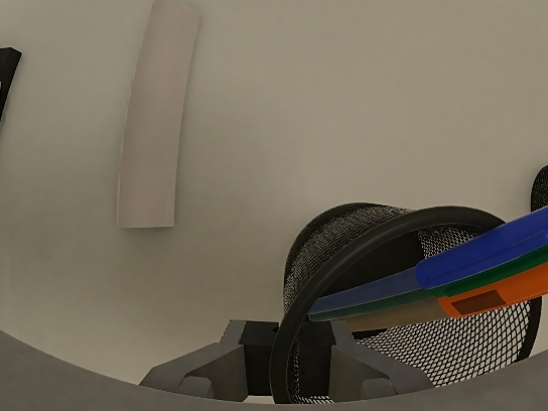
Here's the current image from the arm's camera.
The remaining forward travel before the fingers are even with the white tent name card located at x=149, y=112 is 119 mm.
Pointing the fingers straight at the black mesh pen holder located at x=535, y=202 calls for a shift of 259 mm right and 33 mm up.
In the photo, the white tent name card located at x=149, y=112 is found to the left of the gripper.
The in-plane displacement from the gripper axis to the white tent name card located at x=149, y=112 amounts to 112 mm left and 109 mm up.
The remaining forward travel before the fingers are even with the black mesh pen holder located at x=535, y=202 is 142 mm.
